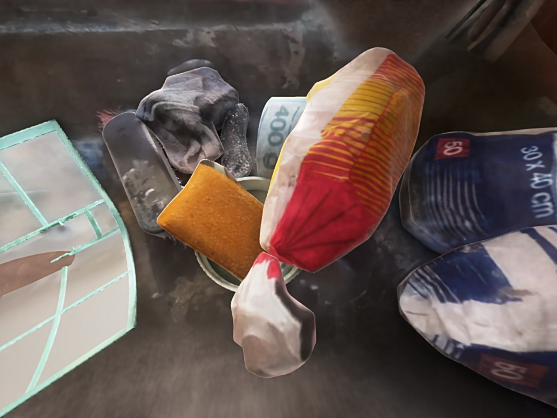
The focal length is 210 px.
In the actual world, the spot at pixel (284, 138) is how far from the grey rag at (172, 113), in cm? Number only. -> 15.0
Which is farther from the spot the photo was taken from, the spot at pixel (327, 48) or the spot at pixel (284, 138)? -> spot at pixel (327, 48)
please estimate depth for the grey rag at (172, 113)
Measure in cm. Number only. -> 24.8
